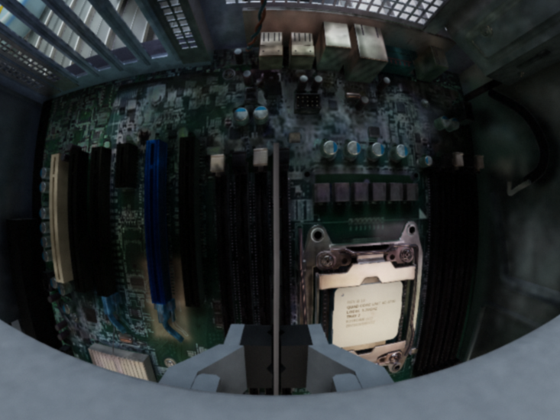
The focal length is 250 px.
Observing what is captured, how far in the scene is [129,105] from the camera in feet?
0.42

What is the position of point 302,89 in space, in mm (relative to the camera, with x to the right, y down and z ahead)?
(12, -68, 130)

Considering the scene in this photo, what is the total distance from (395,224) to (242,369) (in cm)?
11.2

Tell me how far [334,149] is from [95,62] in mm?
184

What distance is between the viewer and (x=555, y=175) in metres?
0.07

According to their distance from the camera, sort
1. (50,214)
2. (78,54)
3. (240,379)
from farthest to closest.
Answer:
(50,214) → (78,54) → (240,379)

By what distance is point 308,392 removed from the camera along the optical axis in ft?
0.44

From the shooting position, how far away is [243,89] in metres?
0.13

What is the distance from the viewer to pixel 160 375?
130mm

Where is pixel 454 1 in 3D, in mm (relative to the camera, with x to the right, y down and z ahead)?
(86, -103, 71)

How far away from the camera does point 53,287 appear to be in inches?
4.66

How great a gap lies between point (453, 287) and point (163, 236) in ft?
0.59

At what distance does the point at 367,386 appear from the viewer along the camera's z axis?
0.04 meters

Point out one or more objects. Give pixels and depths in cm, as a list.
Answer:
- ram stick [277,265]: 6.6 cm

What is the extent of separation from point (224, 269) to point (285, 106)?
0.10 metres

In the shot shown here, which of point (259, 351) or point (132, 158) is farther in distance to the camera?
point (132, 158)

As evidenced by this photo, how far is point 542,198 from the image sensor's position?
0.268 feet

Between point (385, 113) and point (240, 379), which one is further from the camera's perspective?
point (385, 113)
